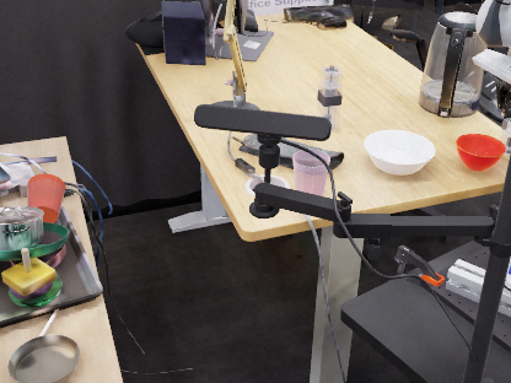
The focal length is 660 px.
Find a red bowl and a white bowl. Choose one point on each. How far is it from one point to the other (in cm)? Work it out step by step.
Red bowl: pixel (491, 149), depth ~ 150.1 cm
White bowl: pixel (390, 146), depth ~ 151.6 cm
Offset across the image ~ 23.0 cm
Depth offset = 151.6 - 150.1 = 1.5 cm
Straight-line distance = sqrt(offset across the image**2 + depth offset**2) = sqrt(23.0**2 + 1.5**2) = 23.0 cm
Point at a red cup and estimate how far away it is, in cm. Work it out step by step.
Location: (43, 197)
Edges: (27, 193), (62, 201)
Span in pixels = sqrt((62 - 27)**2 + (201 - 193)**2) = 36 px
True span ~ 7.0 cm
Depth = focal length * true span / span in pixels = 660 * 7.0 / 36 = 128.3 cm
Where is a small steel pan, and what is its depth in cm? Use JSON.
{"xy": [57, 366], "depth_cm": 104.8}
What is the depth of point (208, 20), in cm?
200.9
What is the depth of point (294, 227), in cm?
127.7
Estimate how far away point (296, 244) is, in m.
2.52
